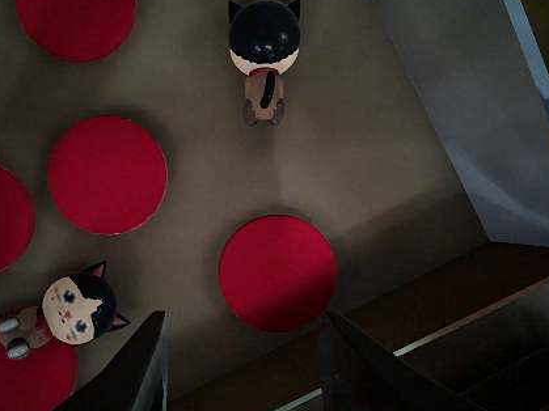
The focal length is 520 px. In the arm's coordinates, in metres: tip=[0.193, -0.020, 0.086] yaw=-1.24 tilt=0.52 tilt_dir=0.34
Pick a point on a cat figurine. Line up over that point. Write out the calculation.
Cat figurine: pixel (257, 33)
Spot straight below the gripper: (228, 290)
Gap right in the image ≈ 0.009 m
Gap up in the image ≈ 0.091 m
Image right, in the arm's axes = (cos(yaw), sin(yaw)) = (cos(-1.24), sin(-1.24)) = (0.325, -0.946)
Image up, in the arm's axes = (-sin(yaw), cos(yaw)) = (0.946, 0.325)
Move = gap right × image right + gap up × image up = 0.009 × (0.325, -0.946) + 0.091 × (0.946, 0.325) = (0.089, 0.021) m
New position = tip + move = (0.193, -0.020) + (0.089, 0.021) = (0.282, 0.001) m
Length of the move = √(0.089² + 0.021²) = 0.091 m
Lined up already (within 0.02 m)? 0.091 ≥ 0.02, so no
